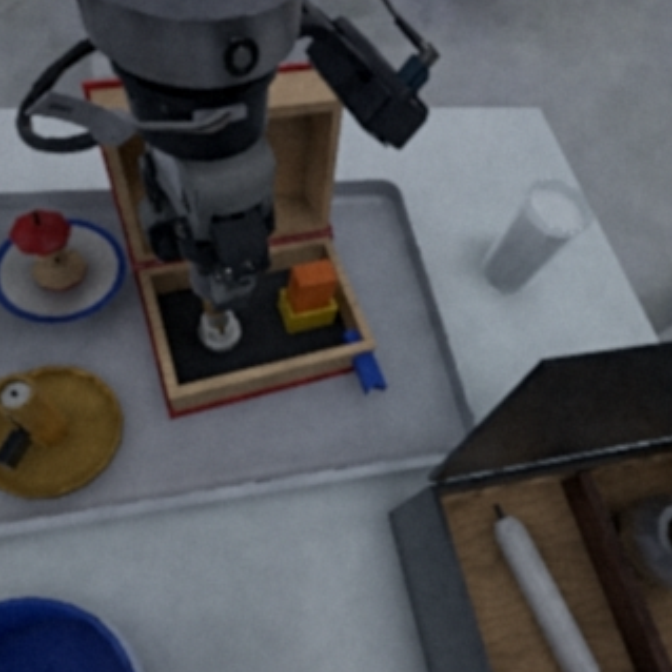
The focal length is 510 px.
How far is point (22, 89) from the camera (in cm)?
151.8
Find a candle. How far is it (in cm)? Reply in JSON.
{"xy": [525, 552], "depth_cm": 28.6}
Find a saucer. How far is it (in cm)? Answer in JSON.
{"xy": [26, 291], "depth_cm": 39.0}
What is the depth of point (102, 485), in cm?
34.7
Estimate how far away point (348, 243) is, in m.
0.467
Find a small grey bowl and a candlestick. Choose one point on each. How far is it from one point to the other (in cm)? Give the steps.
Small grey bowl: at (643, 531), depth ≈ 30.2 cm
Candlestick: at (15, 439), depth ≈ 31.1 cm
Gap across the image ≈ 37.9 cm
Depth gap = 31.1 − 30.2 = 0.9 cm
Straight-line distance = √(gap across the image² + depth gap²) = √(37.9² + 0.9²) = 37.9 cm
